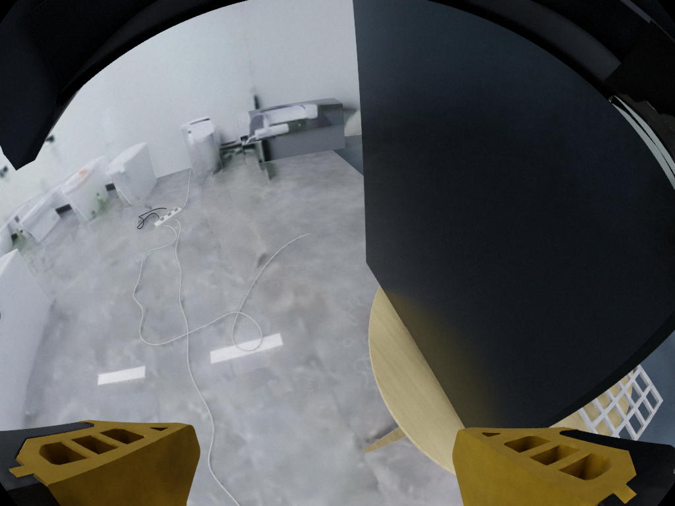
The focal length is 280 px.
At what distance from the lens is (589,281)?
0.369 ft

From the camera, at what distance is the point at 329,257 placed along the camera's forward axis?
5.401ft

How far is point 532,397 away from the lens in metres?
0.169

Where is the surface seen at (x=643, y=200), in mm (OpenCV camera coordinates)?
(138, -24, 71)

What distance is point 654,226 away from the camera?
0.067m

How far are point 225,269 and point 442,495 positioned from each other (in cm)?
160.3

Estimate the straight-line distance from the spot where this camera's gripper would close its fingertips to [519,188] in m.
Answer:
0.178

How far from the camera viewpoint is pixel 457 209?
0.744ft

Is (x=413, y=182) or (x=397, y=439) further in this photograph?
(x=397, y=439)

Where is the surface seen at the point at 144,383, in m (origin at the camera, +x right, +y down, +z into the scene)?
(-0.945, 0.639, 1.043)

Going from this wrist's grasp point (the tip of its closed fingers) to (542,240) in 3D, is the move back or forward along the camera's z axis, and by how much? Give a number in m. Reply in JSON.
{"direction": "forward", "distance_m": 0.070}

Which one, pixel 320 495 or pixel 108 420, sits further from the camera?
pixel 108 420

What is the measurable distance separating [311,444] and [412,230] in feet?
3.087

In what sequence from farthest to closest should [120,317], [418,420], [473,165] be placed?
[120,317]
[418,420]
[473,165]

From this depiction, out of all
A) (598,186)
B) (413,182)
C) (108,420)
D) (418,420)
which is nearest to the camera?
(598,186)

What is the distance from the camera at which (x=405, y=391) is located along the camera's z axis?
36.0 cm

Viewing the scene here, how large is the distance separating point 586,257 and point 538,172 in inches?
2.24

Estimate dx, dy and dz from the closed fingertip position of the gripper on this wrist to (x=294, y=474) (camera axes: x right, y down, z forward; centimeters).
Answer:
(-14.8, 73.5, 71.0)

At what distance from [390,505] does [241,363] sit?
85.7 cm

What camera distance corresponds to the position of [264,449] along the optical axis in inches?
33.84

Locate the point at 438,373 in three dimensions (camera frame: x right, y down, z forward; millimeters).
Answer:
(138, 164, 343)

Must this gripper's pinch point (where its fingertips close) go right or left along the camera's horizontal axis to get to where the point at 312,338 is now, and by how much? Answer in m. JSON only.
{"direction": "left", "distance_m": 0.108}

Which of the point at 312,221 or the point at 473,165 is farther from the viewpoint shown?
the point at 312,221

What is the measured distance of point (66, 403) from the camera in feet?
2.867

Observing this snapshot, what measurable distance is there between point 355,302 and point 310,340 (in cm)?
30.3

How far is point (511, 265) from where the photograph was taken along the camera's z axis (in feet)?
0.584

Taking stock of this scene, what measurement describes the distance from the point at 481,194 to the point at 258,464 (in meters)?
1.113
